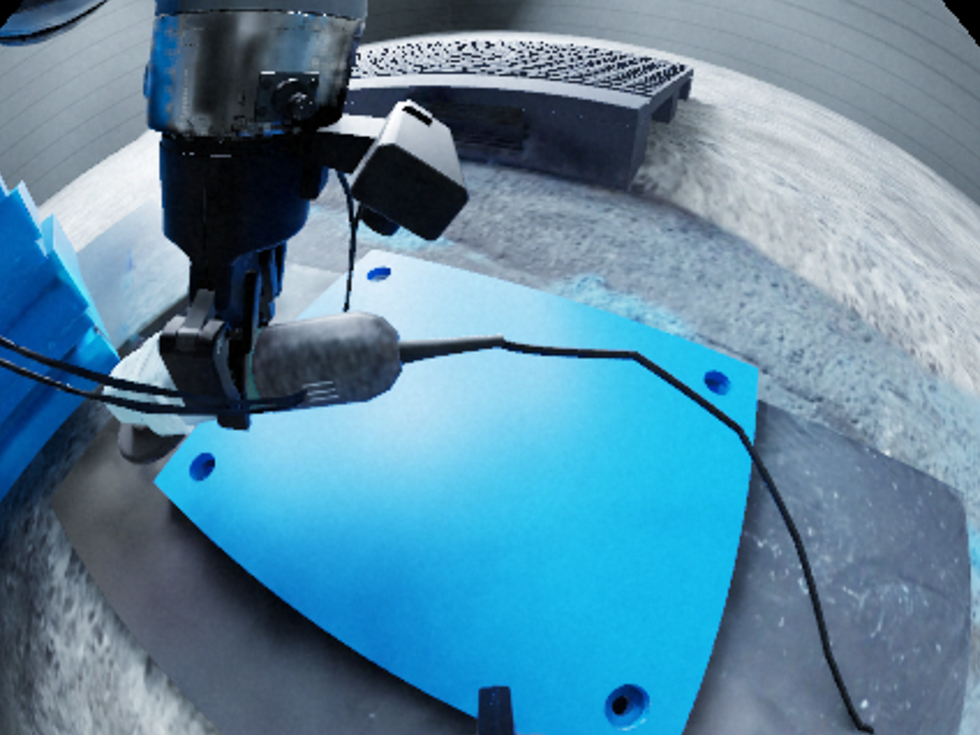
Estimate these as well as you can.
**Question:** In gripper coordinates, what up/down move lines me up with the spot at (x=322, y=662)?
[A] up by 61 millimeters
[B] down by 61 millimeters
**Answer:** [B] down by 61 millimeters

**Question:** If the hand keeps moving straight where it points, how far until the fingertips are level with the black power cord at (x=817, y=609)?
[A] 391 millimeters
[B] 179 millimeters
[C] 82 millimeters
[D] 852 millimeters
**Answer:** [C] 82 millimeters

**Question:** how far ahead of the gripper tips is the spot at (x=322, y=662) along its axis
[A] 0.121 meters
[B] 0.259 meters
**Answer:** [A] 0.121 meters

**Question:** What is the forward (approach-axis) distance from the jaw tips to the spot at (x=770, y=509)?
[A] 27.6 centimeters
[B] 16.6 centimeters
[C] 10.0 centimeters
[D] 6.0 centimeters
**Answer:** [B] 16.6 centimeters

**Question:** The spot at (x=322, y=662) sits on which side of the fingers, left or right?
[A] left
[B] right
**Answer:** [A] left

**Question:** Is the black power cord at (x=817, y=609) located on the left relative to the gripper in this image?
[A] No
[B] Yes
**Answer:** [A] No

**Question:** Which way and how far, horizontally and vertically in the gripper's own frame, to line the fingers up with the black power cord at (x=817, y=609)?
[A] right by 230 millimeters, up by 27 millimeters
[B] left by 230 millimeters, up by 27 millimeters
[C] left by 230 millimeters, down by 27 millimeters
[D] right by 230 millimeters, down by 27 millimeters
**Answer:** [D] right by 230 millimeters, down by 27 millimeters

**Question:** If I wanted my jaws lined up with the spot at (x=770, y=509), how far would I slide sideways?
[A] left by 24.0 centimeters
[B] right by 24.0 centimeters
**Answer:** [B] right by 24.0 centimeters

